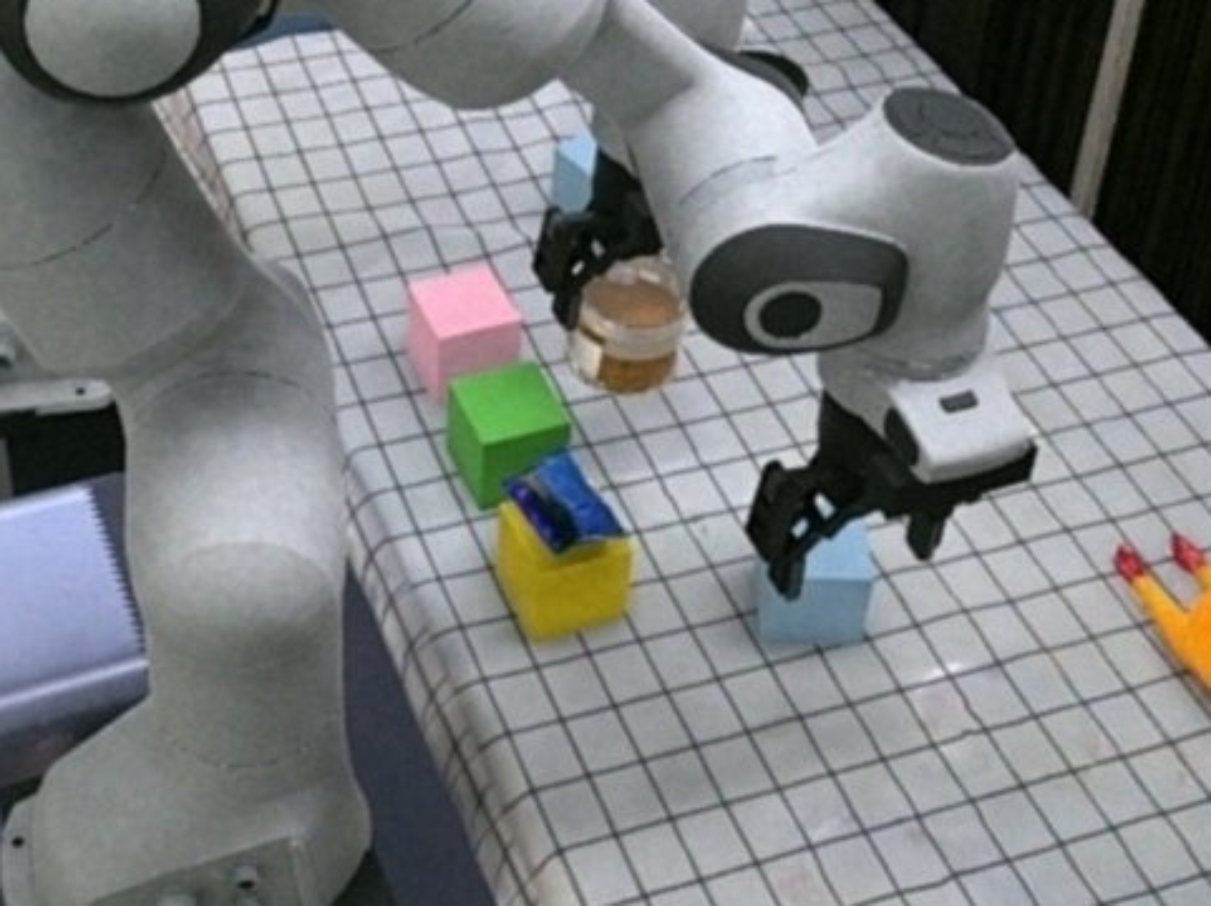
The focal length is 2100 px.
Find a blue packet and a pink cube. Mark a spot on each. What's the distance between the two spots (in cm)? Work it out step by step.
Blue packet: pixel (560, 489), depth: about 143.1 cm
Pink cube: pixel (446, 343), depth: about 159.6 cm
Difference across the image: about 12.3 cm
Depth difference = 159.6 - 143.1 = 16.5 cm
Total distance = sqrt(difference across the image^2 + depth difference^2) = sqrt(12.3^2 + 16.5^2) = 20.6 cm
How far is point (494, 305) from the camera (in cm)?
162.2
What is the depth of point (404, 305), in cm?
172.4
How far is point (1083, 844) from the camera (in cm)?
134.7
